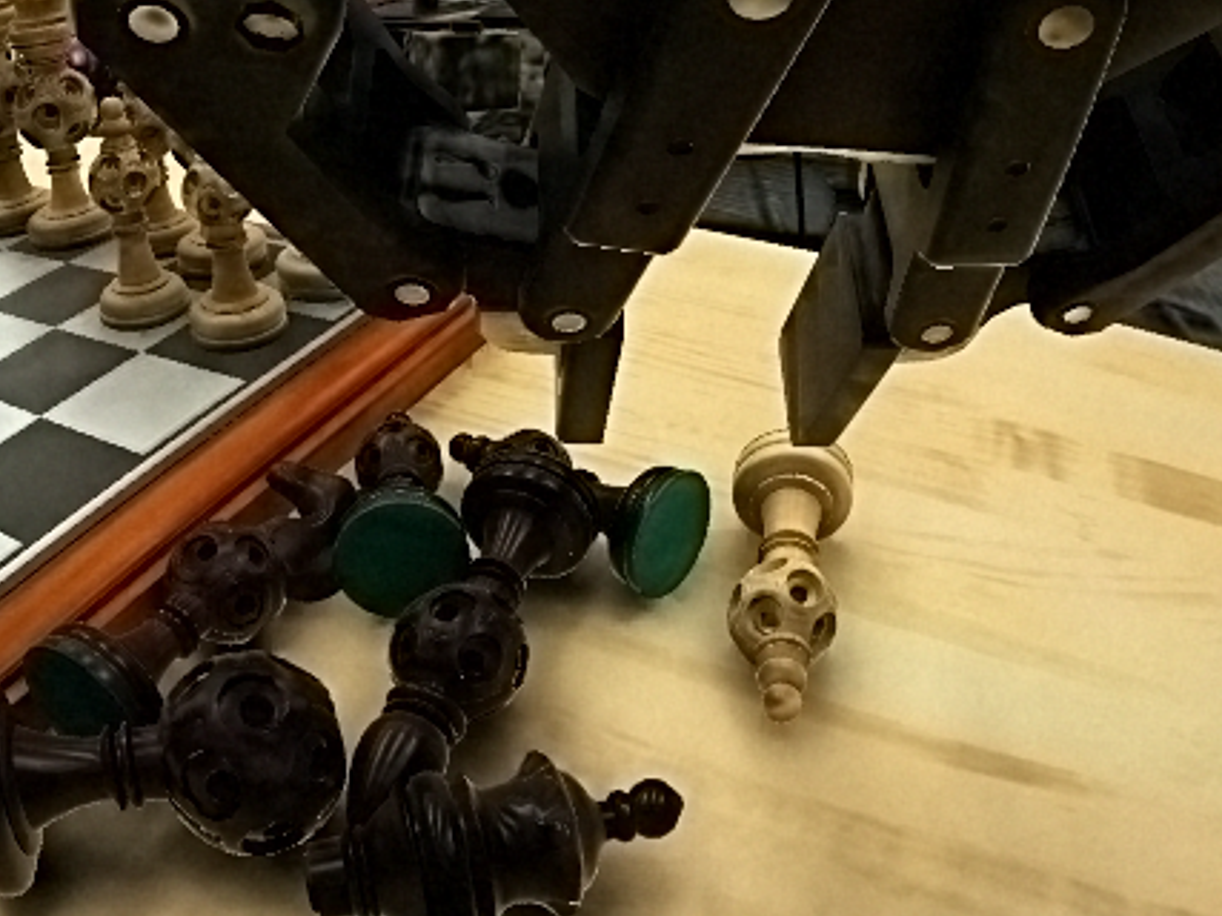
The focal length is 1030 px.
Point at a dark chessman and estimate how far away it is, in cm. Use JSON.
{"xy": [433, 668], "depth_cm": 17.8}
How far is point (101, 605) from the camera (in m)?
0.199
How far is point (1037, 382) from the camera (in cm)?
30.0
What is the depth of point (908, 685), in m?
0.195
